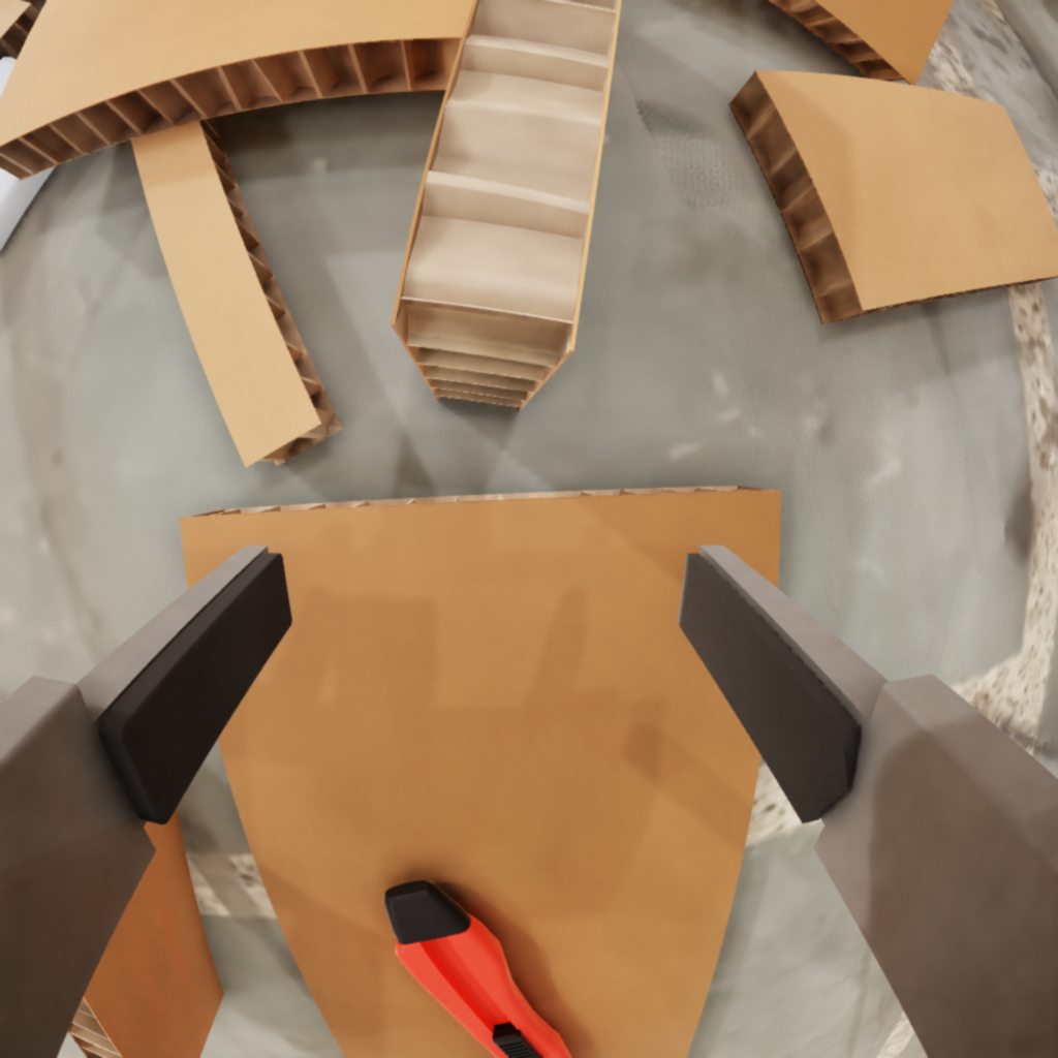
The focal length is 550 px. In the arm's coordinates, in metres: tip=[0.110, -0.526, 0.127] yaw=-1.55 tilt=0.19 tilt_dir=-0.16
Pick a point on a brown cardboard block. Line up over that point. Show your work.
Brown cardboard block: pixel (495, 267)
Spot straight below the gripper: (479, 533)
Error right in the picture ≈ 0.002 m
Error up in the picture ≈ 0.048 m
Picture right, in the arm's axes = (cos(yaw), sin(yaw)) = (cos(-1.55), sin(-1.55)) = (0.021, -1.000)
Picture up, in the arm's axes = (-sin(yaw), cos(yaw)) = (1.000, 0.021)
Move = error right * picture right + error up * picture up = 0.002 * (0.021, -1.000) + 0.048 * (1.000, 0.021) = (0.048, -0.001) m
New position = tip + move = (0.110, -0.526) + (0.048, -0.001) = (0.158, -0.527) m
Length of the move = sqrt(0.048^2 + (-0.001)^2) = 0.048 m
Lined up before the move (within 0.02 m)? 0.048 >= 0.02, so no
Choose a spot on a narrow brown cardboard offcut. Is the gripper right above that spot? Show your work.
Narrow brown cardboard offcut: pixel (275, 408)
Spot straight below the gripper: (479, 533)
Error right in the picture ≈ -0.056 m
Error up in the picture ≈ 0.035 m
Picture right, in the arm's axes = (cos(yaw), sin(yaw)) = (cos(-1.55), sin(-1.55)) = (0.021, -1.000)
Picture up, in the arm's axes = (-sin(yaw), cos(yaw)) = (1.000, 0.021)
Move = error right * picture right + error up * picture up = -0.056 * (0.021, -1.000) + 0.035 * (1.000, 0.021) = (0.034, 0.057) m
New position = tip + move = (0.110, -0.526) + (0.034, 0.057) = (0.144, -0.469) m
Length of the move = sqrt(0.034^2 + 0.057^2) = 0.066 m
Lined up (within 0.02 m)? 0.066 >= 0.02, so no
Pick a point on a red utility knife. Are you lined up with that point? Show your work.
Red utility knife: pixel (483, 975)
Spot straight below the gripper: (479, 533)
Error right in the picture ≈ -0.004 m
Error up in the picture ≈ -0.158 m
Picture right, in the arm's axes = (cos(yaw), sin(yaw)) = (cos(-1.55), sin(-1.55)) = (0.021, -1.000)
Picture up, in the arm's axes = (-sin(yaw), cos(yaw)) = (1.000, 0.021)
Move = error right * picture right + error up * picture up = -0.004 * (0.021, -1.000) + (-0.158) * (1.000, 0.021) = (-0.158, 0.001) m
New position = tip + move = (0.110, -0.526) + (-0.158, 0.001) = (-0.048, -0.525) m
Length of the move = sqrt((-0.158)^2 + 0.001^2) = 0.158 m
Lined up (within 0.02 m)? 0.158 >= 0.02, so no
